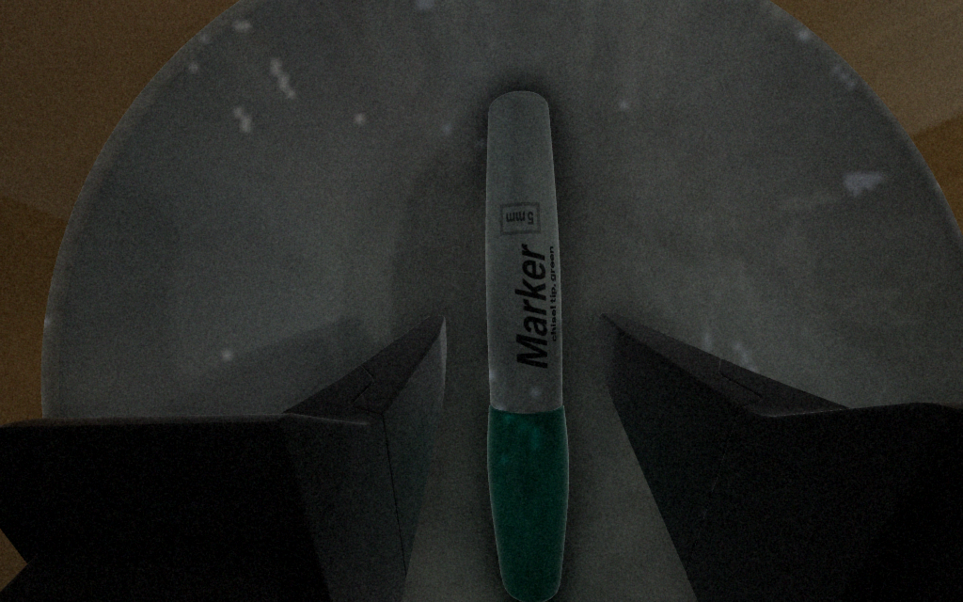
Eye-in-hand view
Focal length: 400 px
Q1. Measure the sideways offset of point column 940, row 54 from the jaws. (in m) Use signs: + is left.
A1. -0.17

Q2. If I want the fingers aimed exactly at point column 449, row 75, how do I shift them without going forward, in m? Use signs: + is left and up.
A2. 0.02, 0.06

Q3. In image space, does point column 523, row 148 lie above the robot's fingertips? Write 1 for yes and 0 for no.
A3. 1

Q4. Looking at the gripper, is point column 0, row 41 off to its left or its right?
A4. left

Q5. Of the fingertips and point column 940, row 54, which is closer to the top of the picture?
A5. point column 940, row 54

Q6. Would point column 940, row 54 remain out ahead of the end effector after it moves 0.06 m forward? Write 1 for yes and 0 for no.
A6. 1

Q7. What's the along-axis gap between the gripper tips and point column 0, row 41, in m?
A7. 0.07

